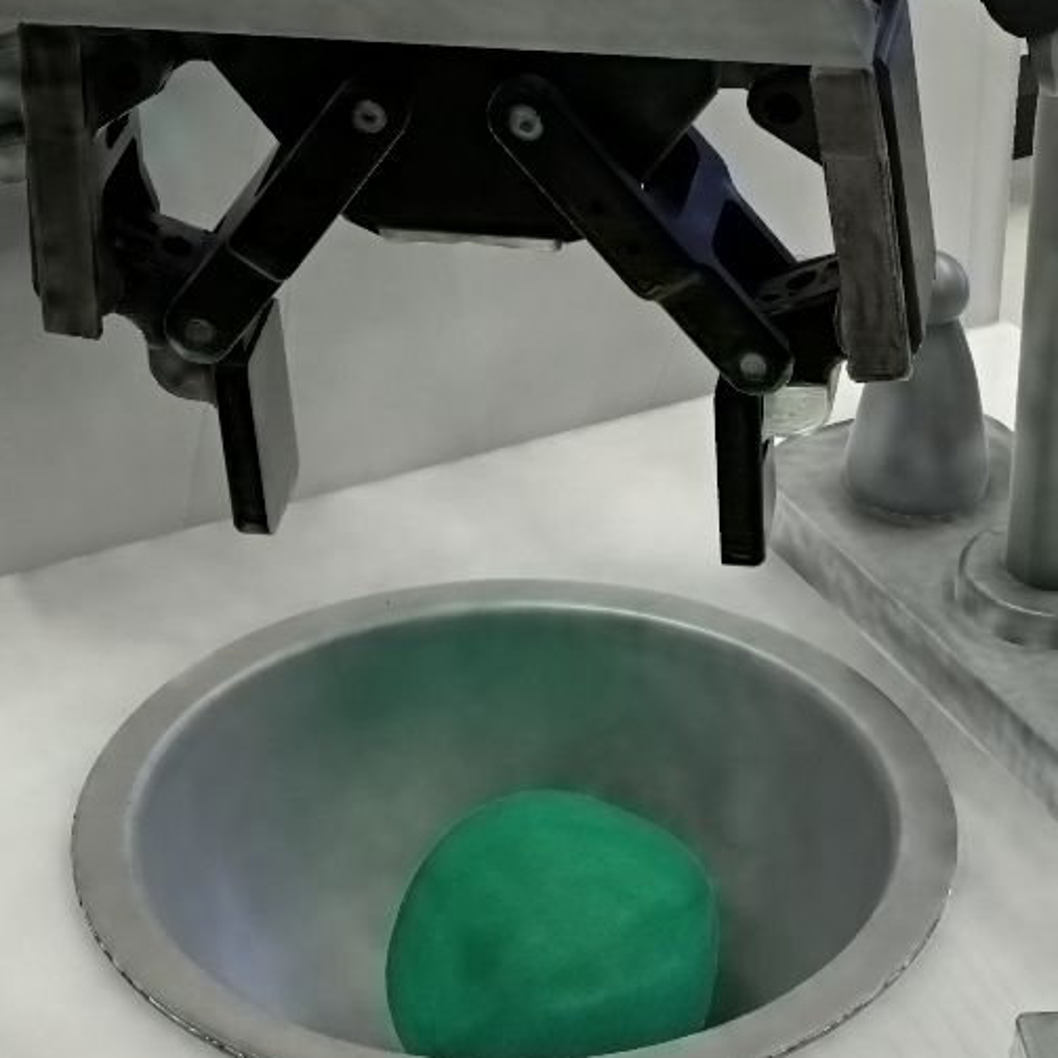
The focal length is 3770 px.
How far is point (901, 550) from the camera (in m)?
0.772
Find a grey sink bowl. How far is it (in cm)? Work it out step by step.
Pixel: (343, 783)
Endpoints: (72, 846), (959, 846)
Apparent size = 959 − 72 = 887 px
Actual size ≈ 16.5 cm
Depth = focal length × actual size ÷ apparent size = 3770 × 16.5 ÷ 887 = 70.1 cm
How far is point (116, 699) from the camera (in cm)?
74.5
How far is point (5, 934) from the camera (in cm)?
68.1
